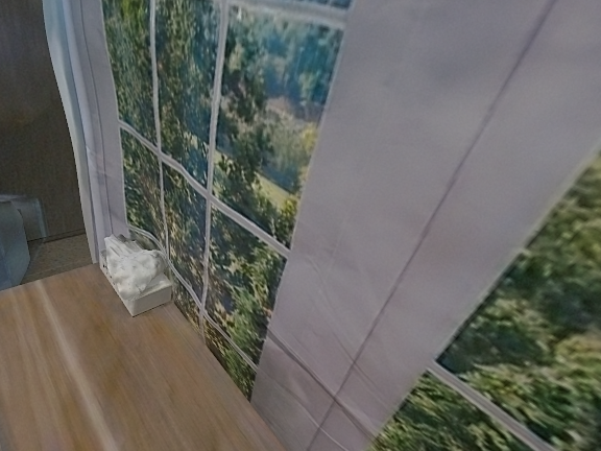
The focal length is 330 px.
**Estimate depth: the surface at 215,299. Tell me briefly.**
About 457 millimeters.

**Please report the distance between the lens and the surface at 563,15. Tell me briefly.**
The depth is 160 millimeters.

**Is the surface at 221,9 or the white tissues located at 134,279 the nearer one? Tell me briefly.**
The surface at 221,9 is nearer the lens.

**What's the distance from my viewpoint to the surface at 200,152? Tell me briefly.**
The depth is 369 millimeters.

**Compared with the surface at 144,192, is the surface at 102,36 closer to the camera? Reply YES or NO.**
YES

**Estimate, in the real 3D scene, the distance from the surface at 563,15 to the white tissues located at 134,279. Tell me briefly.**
I'd say 555 millimeters.

